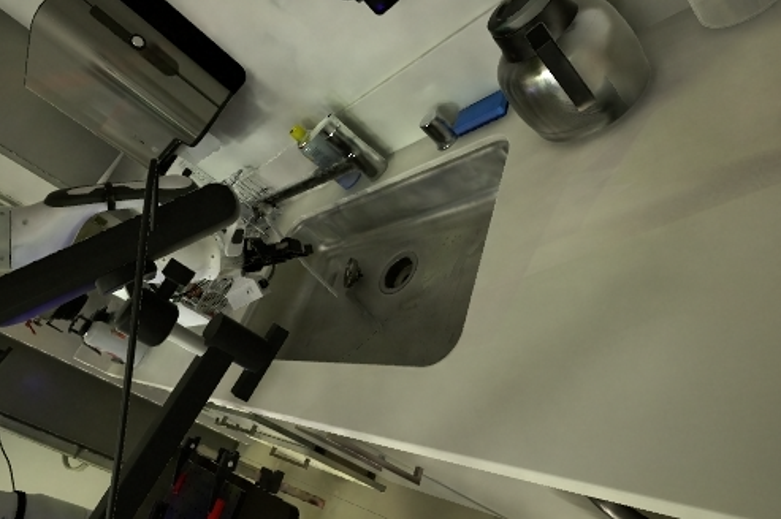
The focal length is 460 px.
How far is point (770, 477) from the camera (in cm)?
30.4
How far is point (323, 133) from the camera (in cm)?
99.0
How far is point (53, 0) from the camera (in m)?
0.84
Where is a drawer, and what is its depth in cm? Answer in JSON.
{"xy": [270, 426], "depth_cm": 128.2}
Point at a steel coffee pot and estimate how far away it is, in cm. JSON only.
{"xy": [561, 67], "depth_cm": 52.7}
